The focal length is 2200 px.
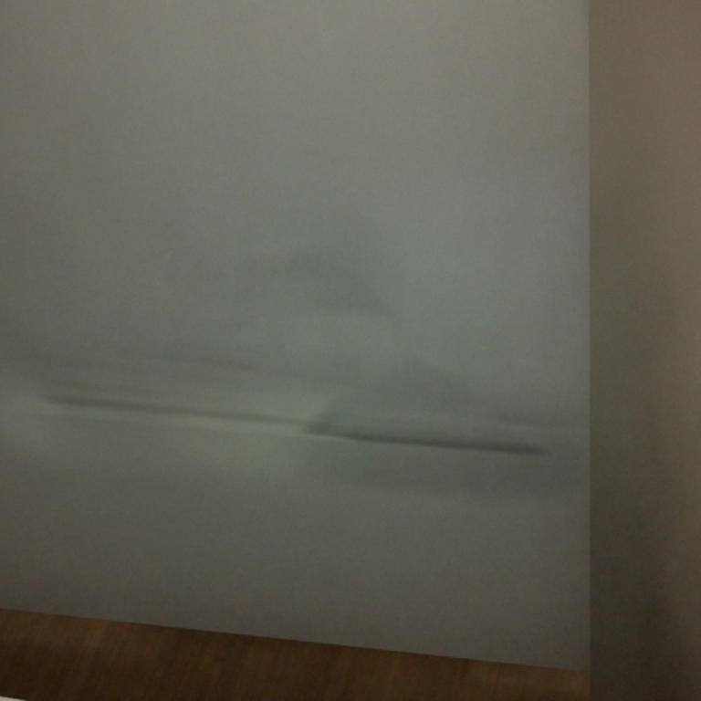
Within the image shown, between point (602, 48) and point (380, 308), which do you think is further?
point (380, 308)

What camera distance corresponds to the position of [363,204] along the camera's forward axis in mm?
3890

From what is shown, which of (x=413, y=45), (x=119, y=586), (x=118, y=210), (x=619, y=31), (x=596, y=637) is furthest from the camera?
(x=119, y=586)

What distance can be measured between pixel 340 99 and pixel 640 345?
0.671 metres

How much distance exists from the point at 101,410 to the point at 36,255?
1.266 ft

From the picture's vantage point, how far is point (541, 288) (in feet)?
12.885

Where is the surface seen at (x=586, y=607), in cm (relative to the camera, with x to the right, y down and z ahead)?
(47.5, 51.8, 442.2)

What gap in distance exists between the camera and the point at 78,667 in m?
4.733

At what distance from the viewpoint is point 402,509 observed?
4.354 meters

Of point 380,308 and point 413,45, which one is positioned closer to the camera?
point 413,45

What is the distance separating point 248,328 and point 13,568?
3.071ft

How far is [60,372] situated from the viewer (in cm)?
430.9

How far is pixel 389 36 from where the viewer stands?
3.654 meters

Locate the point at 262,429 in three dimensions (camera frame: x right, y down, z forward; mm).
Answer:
(-172, 154, 4293)

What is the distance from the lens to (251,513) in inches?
175.20

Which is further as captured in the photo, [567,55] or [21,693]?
[21,693]

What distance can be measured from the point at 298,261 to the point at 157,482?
2.253 ft

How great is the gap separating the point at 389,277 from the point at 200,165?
1.307ft

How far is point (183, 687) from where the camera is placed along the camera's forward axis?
15.310ft

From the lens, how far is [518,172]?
12.386 feet

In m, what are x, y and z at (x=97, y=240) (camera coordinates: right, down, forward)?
(-0.470, -0.204, 4.072)

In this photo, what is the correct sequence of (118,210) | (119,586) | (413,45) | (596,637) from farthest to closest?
(119,586) > (596,637) > (118,210) > (413,45)

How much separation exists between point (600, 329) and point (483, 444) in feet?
1.615
